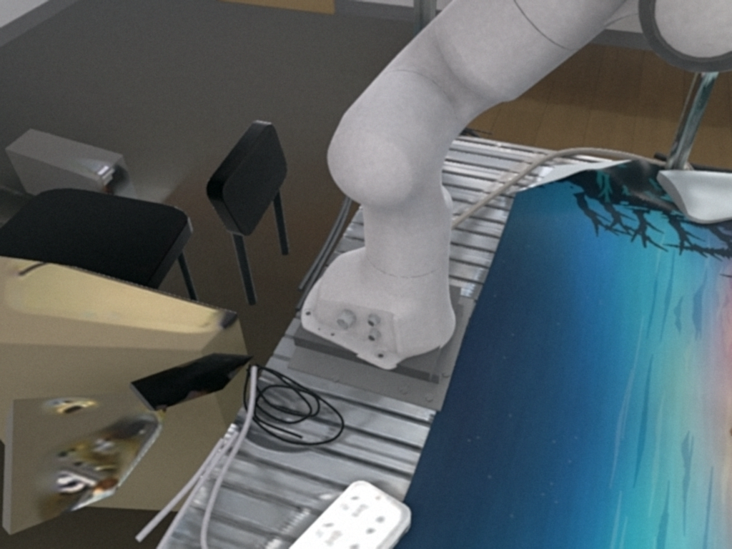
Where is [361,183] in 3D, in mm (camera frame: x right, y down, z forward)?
(-5, -89, 630)

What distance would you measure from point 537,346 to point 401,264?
0.944ft

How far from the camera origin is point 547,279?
3.448ft

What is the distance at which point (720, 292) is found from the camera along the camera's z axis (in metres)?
1.02

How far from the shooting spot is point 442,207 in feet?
2.43

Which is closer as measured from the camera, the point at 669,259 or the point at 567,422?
the point at 567,422

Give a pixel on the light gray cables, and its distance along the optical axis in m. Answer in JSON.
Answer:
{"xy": [230, 460], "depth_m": 0.811}

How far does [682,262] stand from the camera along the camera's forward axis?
3.511 feet

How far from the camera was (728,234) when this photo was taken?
1.12 meters

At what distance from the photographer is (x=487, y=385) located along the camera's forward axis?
905 mm

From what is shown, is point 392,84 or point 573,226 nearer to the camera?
point 392,84

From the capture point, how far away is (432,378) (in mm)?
899

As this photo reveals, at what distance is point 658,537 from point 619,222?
0.57 meters

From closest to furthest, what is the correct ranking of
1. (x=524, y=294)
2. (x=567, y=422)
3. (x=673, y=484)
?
1. (x=673, y=484)
2. (x=567, y=422)
3. (x=524, y=294)

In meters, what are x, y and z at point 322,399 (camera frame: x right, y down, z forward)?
(-0.059, 0.171, 0.889)

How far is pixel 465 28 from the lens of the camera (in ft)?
1.88

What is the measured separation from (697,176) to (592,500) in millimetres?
702

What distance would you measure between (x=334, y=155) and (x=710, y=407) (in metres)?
0.62
